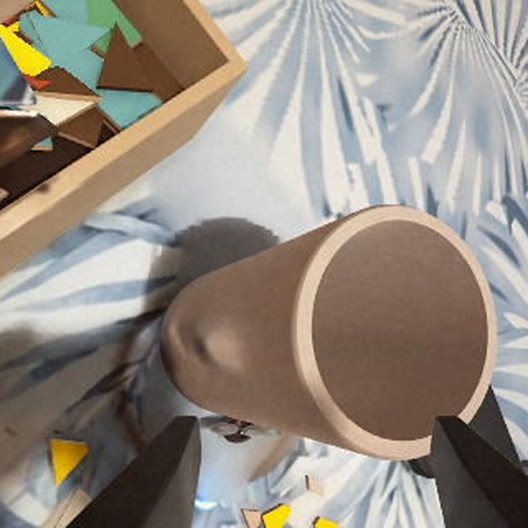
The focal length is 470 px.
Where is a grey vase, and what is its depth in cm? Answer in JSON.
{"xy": [324, 306], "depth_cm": 26.7}
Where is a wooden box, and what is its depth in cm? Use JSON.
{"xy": [15, 230], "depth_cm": 16.5}
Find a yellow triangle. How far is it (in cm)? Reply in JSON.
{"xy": [61, 461], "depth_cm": 22.7}
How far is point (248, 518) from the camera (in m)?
0.269
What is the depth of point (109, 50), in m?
0.220
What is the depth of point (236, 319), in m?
0.177
